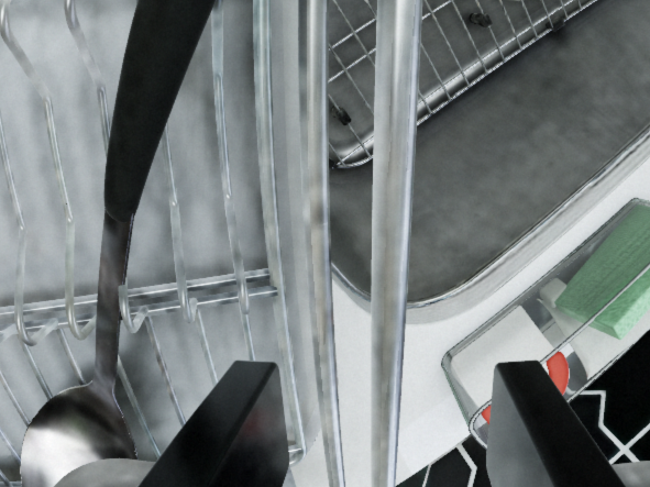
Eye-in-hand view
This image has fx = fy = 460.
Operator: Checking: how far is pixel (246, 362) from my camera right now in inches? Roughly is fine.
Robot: approx. 3 in
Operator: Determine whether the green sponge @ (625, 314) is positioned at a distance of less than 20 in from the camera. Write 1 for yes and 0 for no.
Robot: 1
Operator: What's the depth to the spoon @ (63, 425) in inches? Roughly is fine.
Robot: approx. 8 in
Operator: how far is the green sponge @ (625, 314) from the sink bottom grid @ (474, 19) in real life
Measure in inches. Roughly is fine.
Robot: approx. 14 in
